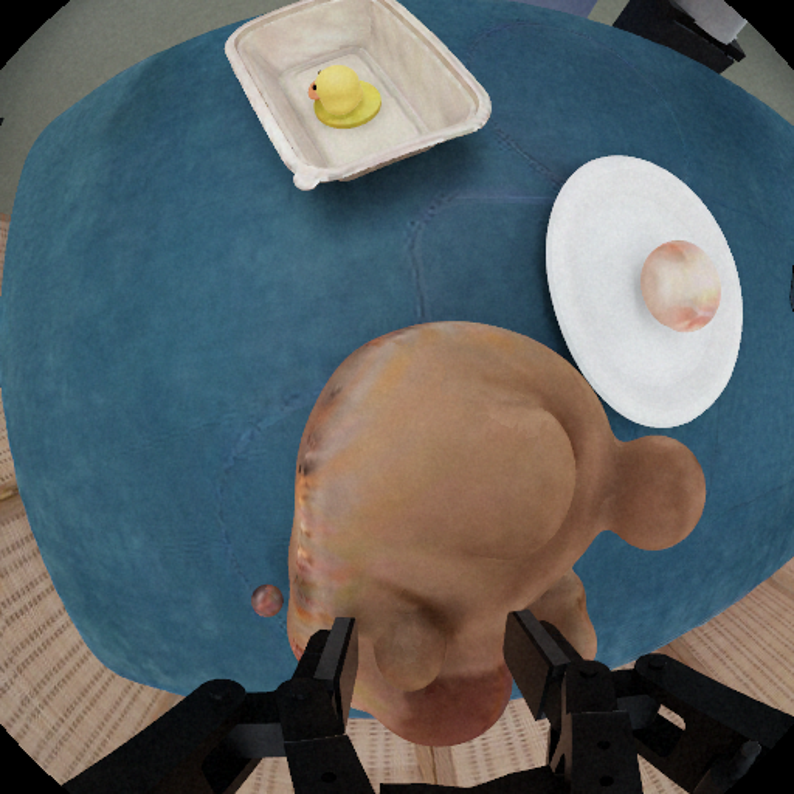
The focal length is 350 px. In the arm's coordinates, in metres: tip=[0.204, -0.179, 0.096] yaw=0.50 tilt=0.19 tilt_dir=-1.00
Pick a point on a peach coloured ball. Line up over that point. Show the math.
Peach coloured ball: at (683, 283)
Going straight down, the gripper lands at: (430, 621)
Error right in the picture ≈ 0.163 m
Error up in the picture ≈ 0.147 m
Picture right, in the arm's axes = (cos(yaw), sin(yaw)) = (cos(0.50), sin(0.50)) = (0.878, 0.479)
Picture up, in the arm's axes = (-sin(yaw), cos(yaw)) = (-0.479, 0.878)
Move = error right × picture right + error up × picture up = 0.163 × (0.878, 0.479) + 0.147 × (-0.479, 0.878) = (0.073, 0.207) m
Goal = tip + move = (0.204, -0.179) + (0.073, 0.207) = (0.277, 0.028) m
Length of the move = √(0.073² + 0.207²) = 0.219 m
Lined up to begin with (within 0.02 m)? 0.219 ≥ 0.02, so no
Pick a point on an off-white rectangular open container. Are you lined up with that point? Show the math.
Off-white rectangular open container: at (278, 84)
Going straight down, the gripper lands at: (430, 621)
Error right in the picture ≈ -0.105 m
Error up in the picture ≈ 0.316 m
Picture right, in the arm's axes = (cos(yaw), sin(yaw)) = (cos(0.50), sin(0.50)) = (0.878, 0.479)
Picture up, in the arm's axes = (-sin(yaw), cos(yaw)) = (-0.479, 0.878)
Move = error right × picture right + error up × picture up = -0.105 × (0.878, 0.479) + 0.316 × (-0.479, 0.878) = (-0.244, 0.227) m
Goal = tip + move = (0.204, -0.179) + (-0.244, 0.227) = (-0.040, 0.048) m
Length of the move = √((-0.244)² + 0.227²) = 0.333 m
Lined up (within 0.02 m)? 0.333 ≥ 0.02, so no
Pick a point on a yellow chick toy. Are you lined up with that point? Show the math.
Yellow chick toy: at (327, 86)
Going straight down, the gripper lands at: (430, 621)
Error right in the picture ≈ -0.056 m
Error up in the picture ≈ 0.271 m
Picture right, in the arm's axes = (cos(yaw), sin(yaw)) = (cos(0.50), sin(0.50)) = (0.878, 0.479)
Picture up, in the arm's axes = (-sin(yaw), cos(yaw)) = (-0.479, 0.878)
Move = error right × picture right + error up × picture up = -0.056 × (0.878, 0.479) + 0.271 × (-0.479, 0.878) = (-0.179, 0.211) m
Goal = tip + move = (0.204, -0.179) + (-0.179, 0.211) = (0.025, 0.032) m
Length of the move = √((-0.179)² + 0.211²) = 0.277 m
Lined up (within 0.02 m)? 0.277 ≥ 0.02, so no
